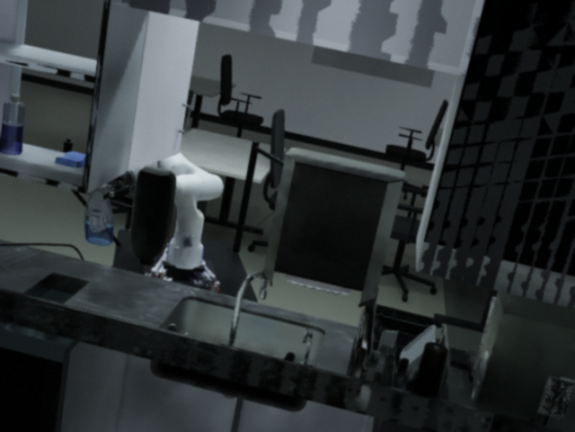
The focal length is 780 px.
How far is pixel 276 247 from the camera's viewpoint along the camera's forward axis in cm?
219.0

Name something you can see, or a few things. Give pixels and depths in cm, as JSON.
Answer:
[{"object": "sink faucet", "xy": [236, 306], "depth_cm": 232.0}, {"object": "blue sponge", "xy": [71, 156], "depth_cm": 244.3}, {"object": "clear bottle", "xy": [9, 144], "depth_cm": 238.7}]

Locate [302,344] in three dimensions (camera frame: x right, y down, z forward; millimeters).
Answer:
(54, 463, 2817)

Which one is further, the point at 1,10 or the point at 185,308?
the point at 185,308

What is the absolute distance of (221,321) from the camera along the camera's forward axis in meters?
2.848

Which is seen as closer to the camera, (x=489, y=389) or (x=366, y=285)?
(x=366, y=285)

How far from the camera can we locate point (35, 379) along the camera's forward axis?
250.4 cm

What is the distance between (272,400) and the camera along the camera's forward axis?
245.7 centimetres

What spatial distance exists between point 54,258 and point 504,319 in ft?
5.407

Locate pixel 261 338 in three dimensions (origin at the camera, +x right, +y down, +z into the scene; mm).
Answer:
(-93, 447, 2837)

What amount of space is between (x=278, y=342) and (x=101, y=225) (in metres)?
0.754

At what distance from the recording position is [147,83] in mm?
2519

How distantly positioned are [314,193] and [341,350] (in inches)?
24.63

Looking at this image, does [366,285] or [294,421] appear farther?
[294,421]

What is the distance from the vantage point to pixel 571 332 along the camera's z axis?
228.7 centimetres

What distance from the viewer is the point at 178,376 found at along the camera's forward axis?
249.1cm

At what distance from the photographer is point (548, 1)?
2.189m

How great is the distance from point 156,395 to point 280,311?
624 mm
